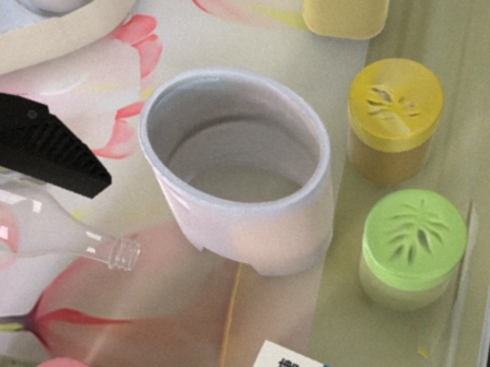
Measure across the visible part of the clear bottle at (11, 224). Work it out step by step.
True size ≈ 5.7 cm
Opposite edges: (2, 253), (26, 181)
Size in the image = √((26 − 2)² + (253 − 181)²) = 76 px
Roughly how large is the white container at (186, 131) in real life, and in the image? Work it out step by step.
True size ≈ 16.3 cm
Opposite edges: (199, 66), (298, 271)
Size in the image = √((298 − 199)² + (271 − 66)²) = 228 px
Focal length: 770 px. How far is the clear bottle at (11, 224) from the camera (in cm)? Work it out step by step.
Distance from the camera = focal length × true size ÷ size in the image = 770 × 5.7 ÷ 76 = 57.8 cm
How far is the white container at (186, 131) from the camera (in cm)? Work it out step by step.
Distance from the camera = focal length × true size ÷ size in the image = 770 × 16.3 ÷ 228 = 55.0 cm
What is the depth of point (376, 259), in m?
0.492
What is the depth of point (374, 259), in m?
0.492
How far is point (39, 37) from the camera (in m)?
0.642
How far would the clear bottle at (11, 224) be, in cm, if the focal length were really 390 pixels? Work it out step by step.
Distance from the camera = focal length × true size ÷ size in the image = 390 × 5.7 ÷ 76 = 29.2 cm
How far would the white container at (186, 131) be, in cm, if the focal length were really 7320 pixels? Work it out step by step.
Distance from the camera = focal length × true size ÷ size in the image = 7320 × 16.3 ÷ 228 = 523.3 cm
